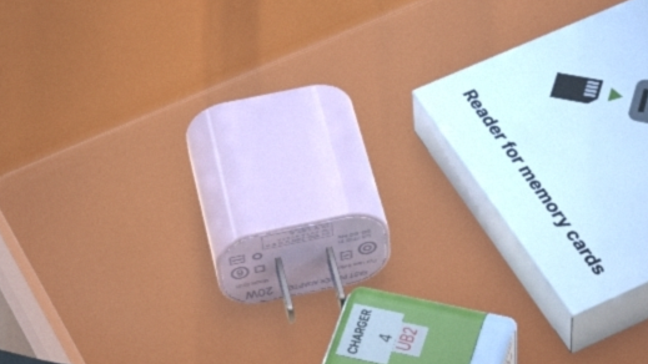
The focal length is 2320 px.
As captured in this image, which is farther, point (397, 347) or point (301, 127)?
point (301, 127)

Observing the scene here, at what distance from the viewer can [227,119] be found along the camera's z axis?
0.57 metres

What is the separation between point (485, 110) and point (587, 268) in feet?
0.18

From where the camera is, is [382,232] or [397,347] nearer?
[397,347]

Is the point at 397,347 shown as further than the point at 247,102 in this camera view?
No

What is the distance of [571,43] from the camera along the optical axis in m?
0.60

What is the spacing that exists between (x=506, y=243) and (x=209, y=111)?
0.265 ft

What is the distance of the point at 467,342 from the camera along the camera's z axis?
1.715ft

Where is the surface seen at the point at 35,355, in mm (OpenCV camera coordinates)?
(-71, 43, 570)

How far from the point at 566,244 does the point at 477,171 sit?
0.103 ft

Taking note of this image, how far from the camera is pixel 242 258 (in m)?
0.56

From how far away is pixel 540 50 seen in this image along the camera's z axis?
1.963ft

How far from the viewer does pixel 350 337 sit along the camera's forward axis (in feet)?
1.72

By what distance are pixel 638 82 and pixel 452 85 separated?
0.155 feet

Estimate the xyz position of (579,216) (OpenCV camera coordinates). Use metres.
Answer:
(0.062, 0.008, 0.563)

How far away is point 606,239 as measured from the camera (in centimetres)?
55.8

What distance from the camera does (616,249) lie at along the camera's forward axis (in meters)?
0.56
